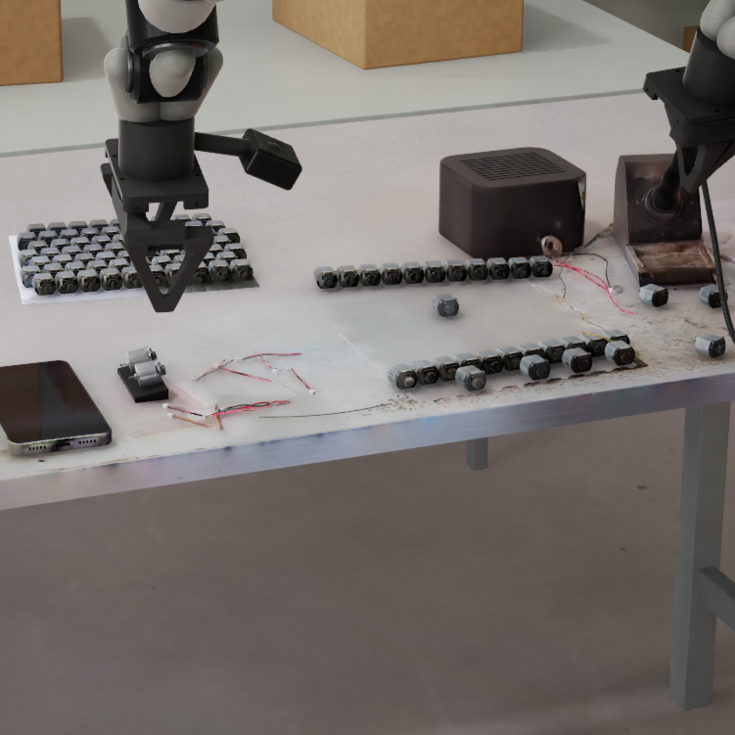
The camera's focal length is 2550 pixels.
I'm trying to tell which is farther from the camera, the point at [313, 8] or the small motor at [573, 356].
[1] the point at [313, 8] [2] the small motor at [573, 356]
Answer:
1
Find the distance between the black phone at [60, 423] and the camera.
[1] 2.0 m [2] 1.1 m
Answer:
1
Along the viewing direction, how far away is the point at [217, 82]?
[1] 4.2 m [2] 2.9 m
Answer:
2
How far is the small motor at [573, 356] located from the black phone at [60, 423]?
[1] 0.4 m [2] 0.8 m
Answer:
1
Distance of the point at [452, 273] from camera < 1 m?
[1] Yes [2] No
Answer:
2
Depth estimate for the point at [50, 247], please.
[1] 0.5 m [2] 2.4 m [3] 4.9 m [4] 1.1 m
Answer:
2
